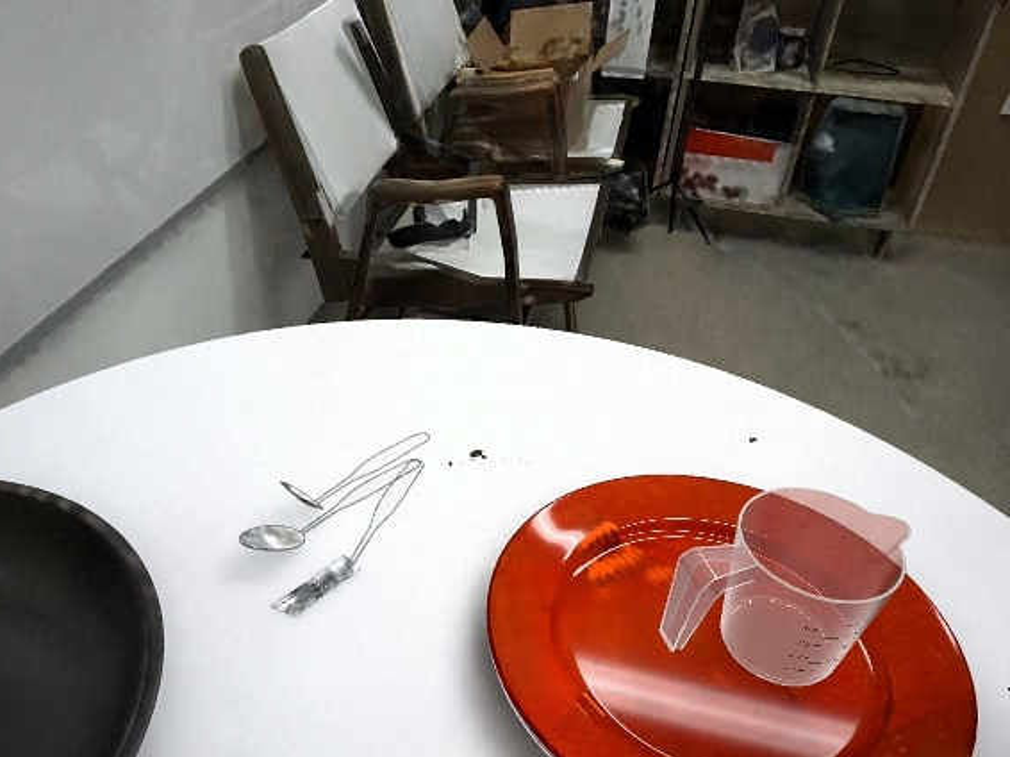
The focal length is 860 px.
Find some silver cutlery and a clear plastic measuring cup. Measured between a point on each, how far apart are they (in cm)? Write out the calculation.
Silver cutlery: at (361, 472), depth: about 61.6 cm
Clear plastic measuring cup: at (798, 575), depth: about 50.6 cm
Difference in the image plane: about 27.1 cm
Depth difference = 61.6 - 50.6 = 11.0 cm
Distance = sqrt(difference in the image plane^2 + depth difference^2) = sqrt(27.1^2 + 11.0^2) = 29.2 cm
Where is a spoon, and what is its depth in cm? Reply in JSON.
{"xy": [281, 534], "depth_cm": 56.9}
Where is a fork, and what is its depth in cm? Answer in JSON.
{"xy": [382, 513], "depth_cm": 58.4}
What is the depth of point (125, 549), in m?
0.481
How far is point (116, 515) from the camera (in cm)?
58.3
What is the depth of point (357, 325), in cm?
77.9
